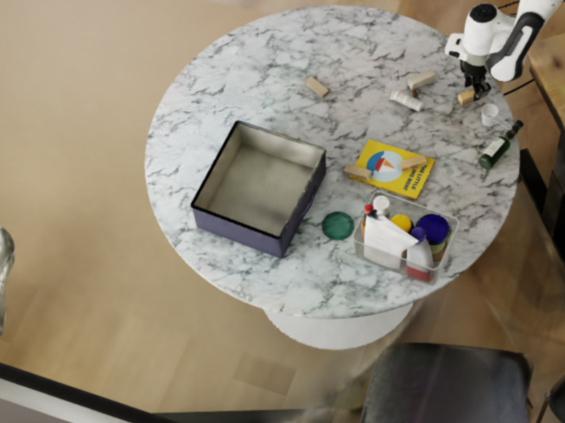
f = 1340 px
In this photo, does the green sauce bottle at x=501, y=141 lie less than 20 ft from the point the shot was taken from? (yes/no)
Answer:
Yes.
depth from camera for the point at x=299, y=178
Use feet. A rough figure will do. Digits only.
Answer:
12
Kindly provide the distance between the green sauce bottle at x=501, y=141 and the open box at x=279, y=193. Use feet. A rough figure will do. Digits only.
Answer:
2
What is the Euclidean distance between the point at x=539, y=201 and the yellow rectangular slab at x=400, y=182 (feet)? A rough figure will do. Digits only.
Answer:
3
